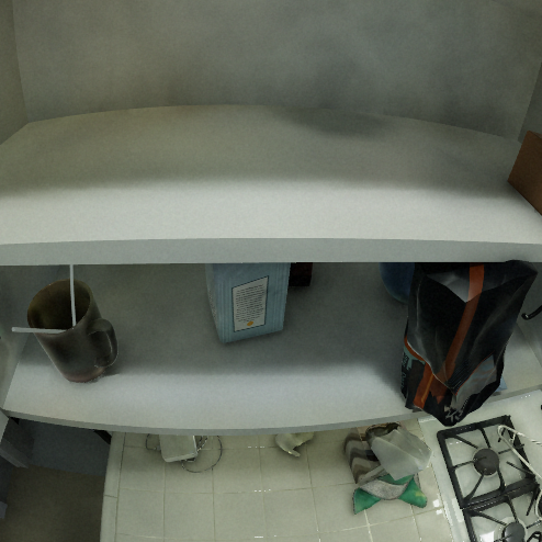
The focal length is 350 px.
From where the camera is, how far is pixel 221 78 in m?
0.372

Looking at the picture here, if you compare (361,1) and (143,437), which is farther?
(143,437)

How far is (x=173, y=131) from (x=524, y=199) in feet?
1.143

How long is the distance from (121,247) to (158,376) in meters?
0.227

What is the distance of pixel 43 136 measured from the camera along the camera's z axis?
12.91 inches

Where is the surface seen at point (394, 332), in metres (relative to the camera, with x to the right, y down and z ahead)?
(0.160, 0.082, 0.437)

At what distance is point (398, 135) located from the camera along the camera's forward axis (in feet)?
1.151

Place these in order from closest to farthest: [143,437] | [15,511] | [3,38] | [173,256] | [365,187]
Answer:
1. [173,256]
2. [365,187]
3. [3,38]
4. [143,437]
5. [15,511]

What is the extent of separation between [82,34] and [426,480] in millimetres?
1050

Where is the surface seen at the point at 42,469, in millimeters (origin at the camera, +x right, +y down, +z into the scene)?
(-1217, 1025, 1385)

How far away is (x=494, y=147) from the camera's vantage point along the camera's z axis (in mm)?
374

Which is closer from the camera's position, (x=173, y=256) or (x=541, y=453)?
(x=173, y=256)

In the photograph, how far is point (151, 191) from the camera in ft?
0.770

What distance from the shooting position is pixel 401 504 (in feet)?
2.129

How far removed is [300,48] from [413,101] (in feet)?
0.531

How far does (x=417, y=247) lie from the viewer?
211mm

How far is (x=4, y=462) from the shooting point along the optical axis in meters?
1.293
